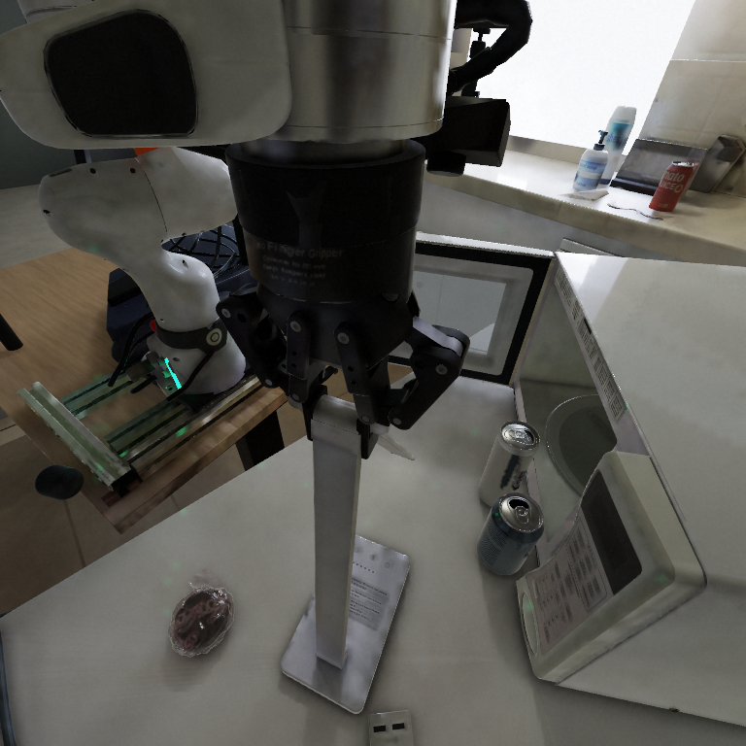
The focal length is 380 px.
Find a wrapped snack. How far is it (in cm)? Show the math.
Pixel: (192, 633)
Edges: (176, 603), (229, 627)
Apparent span = √((229 - 176)² + (627 - 603)²) = 58 px
True span ≈ 7.2 cm
Depth = focal length × true span / apparent span = 380 × 7.2 / 58 = 47.2 cm
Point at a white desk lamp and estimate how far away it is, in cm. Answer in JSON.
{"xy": [347, 602], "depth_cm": 34.4}
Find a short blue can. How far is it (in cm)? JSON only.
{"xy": [508, 531], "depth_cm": 46.3}
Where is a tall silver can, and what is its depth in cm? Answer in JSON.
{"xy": [495, 477], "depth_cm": 56.1}
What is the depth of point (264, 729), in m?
0.406
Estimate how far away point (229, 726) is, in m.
0.408
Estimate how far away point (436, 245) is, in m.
0.652
